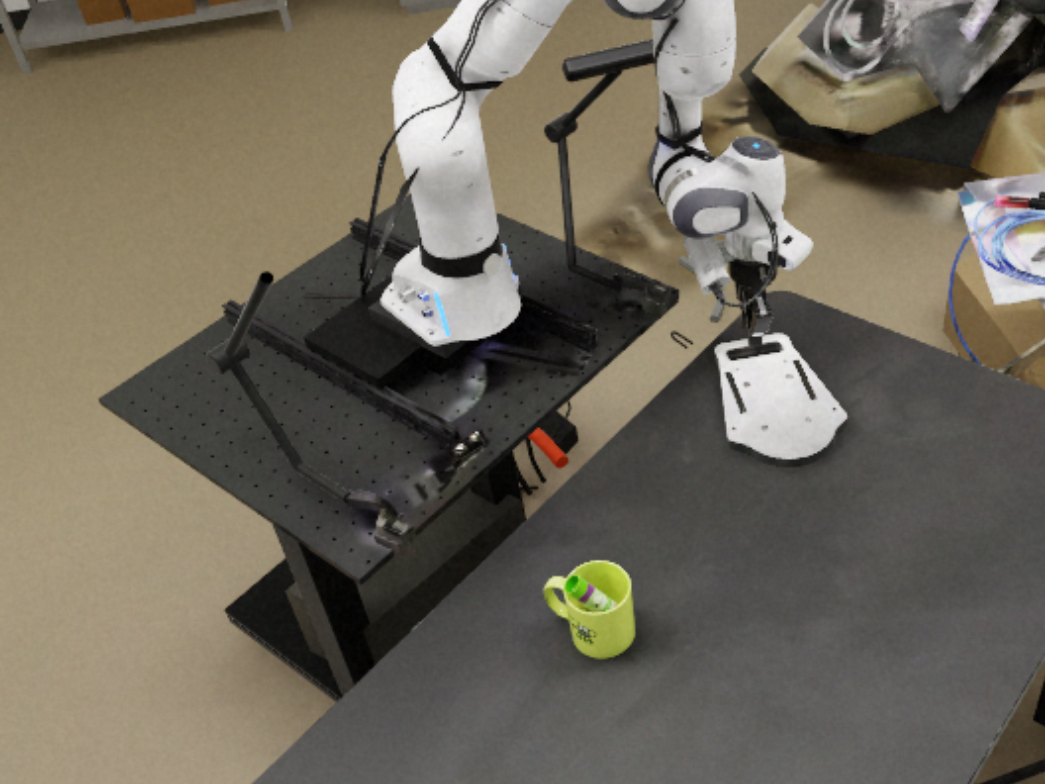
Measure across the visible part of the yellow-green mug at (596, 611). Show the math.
Physical span ≈ 12.3 cm
Opposite edges: (578, 566), (615, 655)
Span in pixels = √((615 − 578)² + (655 − 566)²) = 96 px
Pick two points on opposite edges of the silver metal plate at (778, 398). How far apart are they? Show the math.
Physical span ≈ 16.5 cm
Opposite edges: (724, 409), (829, 393)
Span in pixels = √((829 − 724)² + (409 − 393)²) = 106 px
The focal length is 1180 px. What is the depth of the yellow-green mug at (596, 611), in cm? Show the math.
Distance = focal length × physical span / span in pixels = 1180 × 12.3 / 96 = 151.2 cm
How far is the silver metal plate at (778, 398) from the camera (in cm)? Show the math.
Distance = focal length × physical span / span in pixels = 1180 × 16.5 / 106 = 183.7 cm
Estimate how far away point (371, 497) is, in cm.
158.0
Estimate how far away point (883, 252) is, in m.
3.294
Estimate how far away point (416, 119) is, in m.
1.473
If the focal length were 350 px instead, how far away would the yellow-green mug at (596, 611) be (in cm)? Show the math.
Distance = focal length × physical span / span in pixels = 350 × 12.3 / 96 = 44.8 cm
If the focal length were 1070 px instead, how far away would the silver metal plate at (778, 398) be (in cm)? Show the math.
Distance = focal length × physical span / span in pixels = 1070 × 16.5 / 106 = 166.6 cm
